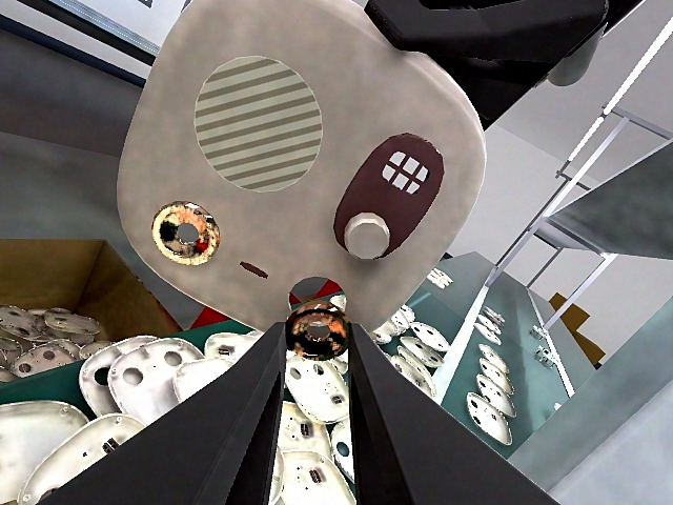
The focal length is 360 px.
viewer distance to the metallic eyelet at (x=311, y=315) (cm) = 10.7
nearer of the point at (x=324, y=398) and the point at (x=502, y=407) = point at (x=324, y=398)
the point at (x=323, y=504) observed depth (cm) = 36.6
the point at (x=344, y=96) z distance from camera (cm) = 10.0
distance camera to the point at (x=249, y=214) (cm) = 11.2
